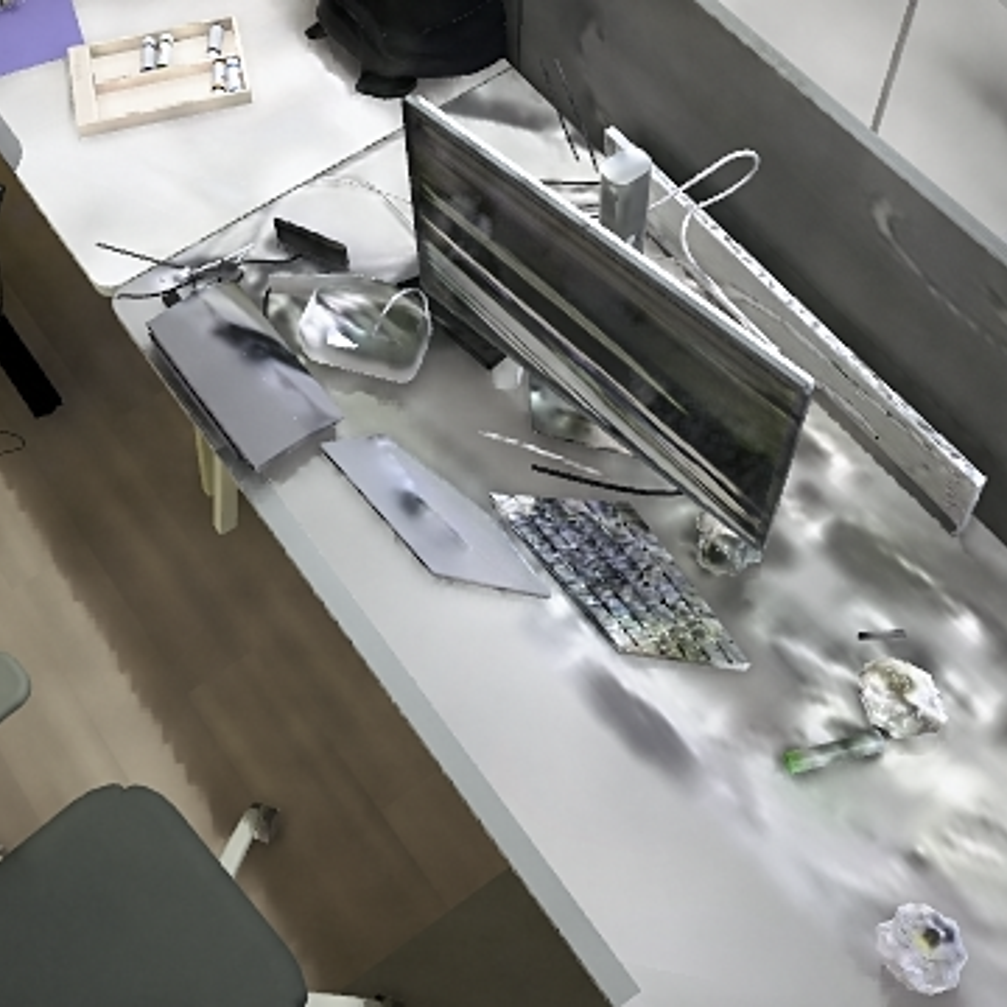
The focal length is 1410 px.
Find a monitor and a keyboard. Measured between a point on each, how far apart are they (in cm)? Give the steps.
Monitor: at (723, 429), depth ≈ 159.3 cm
Keyboard: at (602, 577), depth ≈ 182.1 cm
Gap in the image plane ≈ 20.8 cm
Depth gap = 182.1 − 159.3 = 22.8 cm
Total distance = √(gap in the image plane² + depth gap²) = √(20.8² + 22.8²) = 30.9 cm
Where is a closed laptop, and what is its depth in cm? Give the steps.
Location: (253, 353)
Edge pixels: (202, 402), (283, 341)
Size in the image = √((283 − 202)² + (402 − 341)²) = 101 px
Real size ≈ 15.0 cm
Distance = focal length × real size ÷ size in the image = 1410 × 15.0 ÷ 101 = 209.4 cm
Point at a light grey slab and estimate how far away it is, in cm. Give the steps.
Location: (429, 535)
Edge pixels: (405, 547), (464, 495)
Size in the image = √((464 − 405)² + (547 − 495)²) = 79 px
Real size ≈ 10.9 cm
Distance = focal length × real size ÷ size in the image = 1410 × 10.9 ÷ 79 = 194.5 cm
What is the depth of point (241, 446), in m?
1.92
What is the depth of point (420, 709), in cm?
177.4
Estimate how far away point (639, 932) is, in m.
1.62
